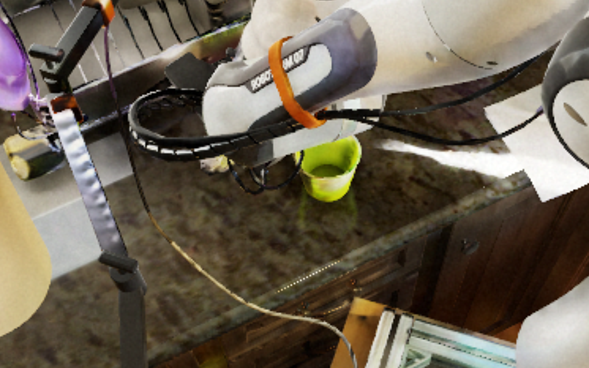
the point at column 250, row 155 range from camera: 76.8 cm
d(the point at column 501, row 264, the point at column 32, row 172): 77.3 cm
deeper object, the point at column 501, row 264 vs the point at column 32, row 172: the point at column 501, row 264
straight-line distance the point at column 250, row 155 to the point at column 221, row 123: 3.8 cm
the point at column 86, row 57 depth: 116.8 cm
